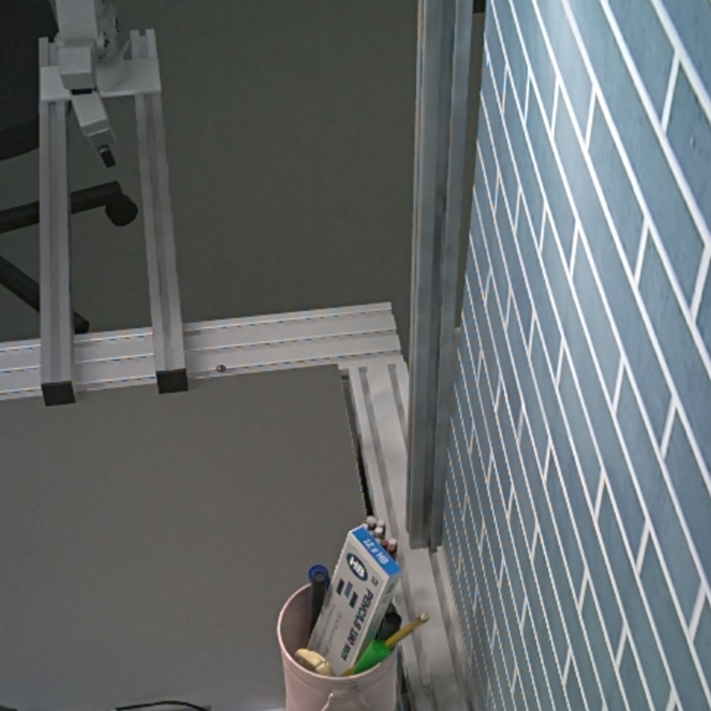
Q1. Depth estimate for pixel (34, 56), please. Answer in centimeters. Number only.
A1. 238.5

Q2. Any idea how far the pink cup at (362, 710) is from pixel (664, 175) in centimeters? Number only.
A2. 69.5

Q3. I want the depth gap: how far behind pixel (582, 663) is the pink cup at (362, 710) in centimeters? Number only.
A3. 35.0

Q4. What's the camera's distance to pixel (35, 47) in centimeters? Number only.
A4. 240.1

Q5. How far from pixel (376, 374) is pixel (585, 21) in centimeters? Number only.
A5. 85.9

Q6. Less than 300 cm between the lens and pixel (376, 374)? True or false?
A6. true

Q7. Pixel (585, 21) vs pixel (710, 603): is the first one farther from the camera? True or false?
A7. true

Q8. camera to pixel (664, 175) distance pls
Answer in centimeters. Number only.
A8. 58.3

